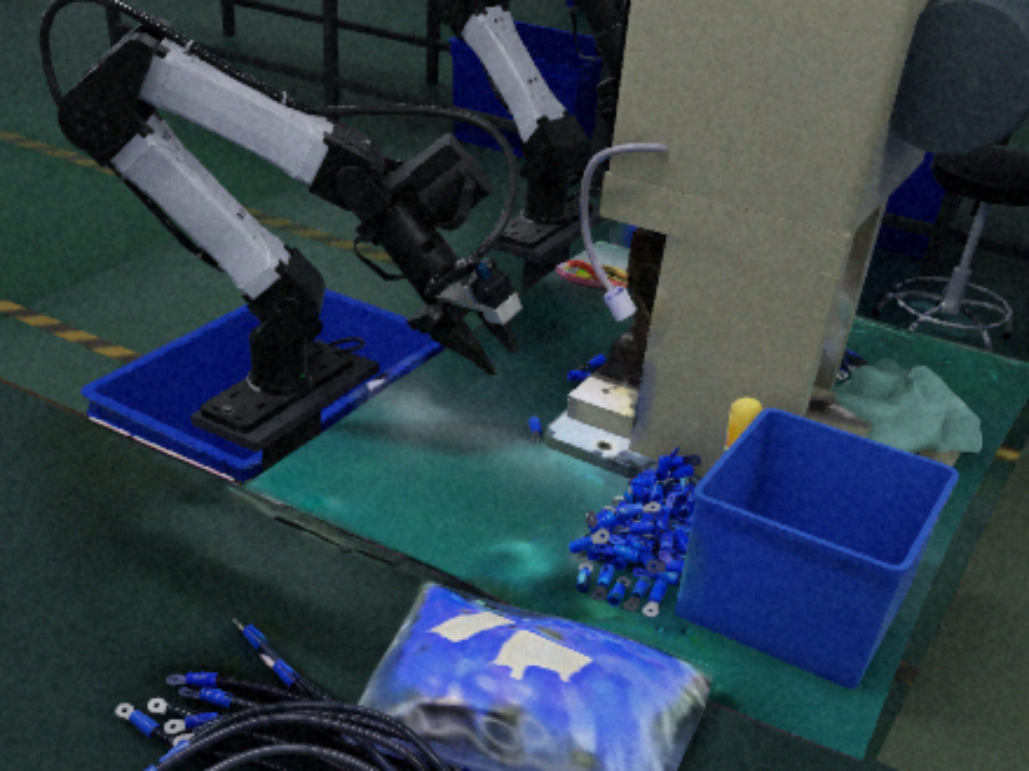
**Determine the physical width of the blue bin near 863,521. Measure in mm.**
It measures about 203 mm.

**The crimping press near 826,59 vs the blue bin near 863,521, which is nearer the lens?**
The crimping press is nearer.

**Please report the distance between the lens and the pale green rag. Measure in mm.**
About 1232 mm from the camera.

